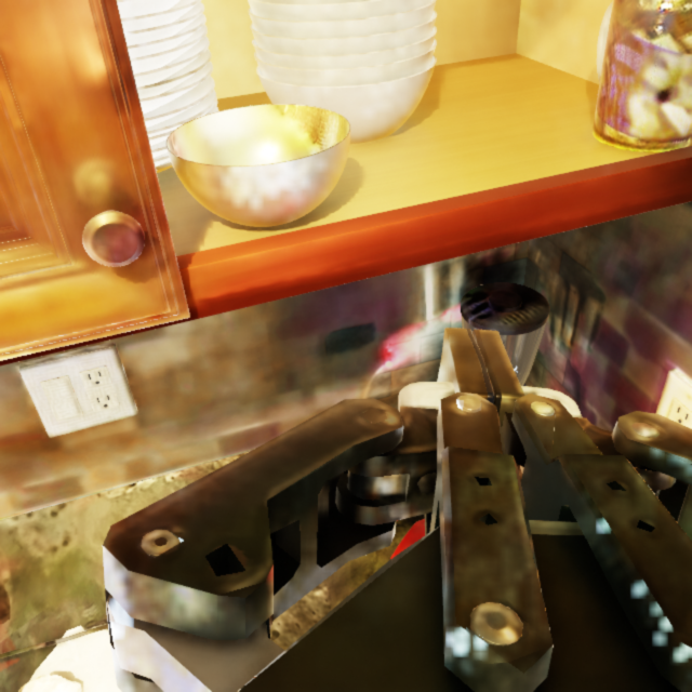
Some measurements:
<question>How wide does the hand have to open to take the shiny bowl @ <223, 173>? Measure in centimetres.</question>
<answer>10.8 centimeters</answer>
